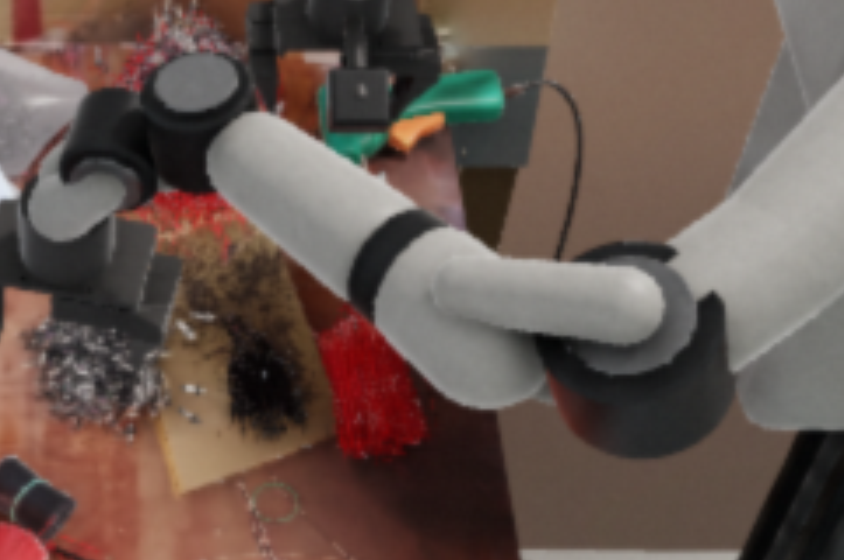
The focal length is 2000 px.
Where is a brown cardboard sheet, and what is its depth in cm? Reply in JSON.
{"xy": [194, 463], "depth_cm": 147.3}
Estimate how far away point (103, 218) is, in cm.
118.1
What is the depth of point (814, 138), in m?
0.944
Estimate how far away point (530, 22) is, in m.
1.752
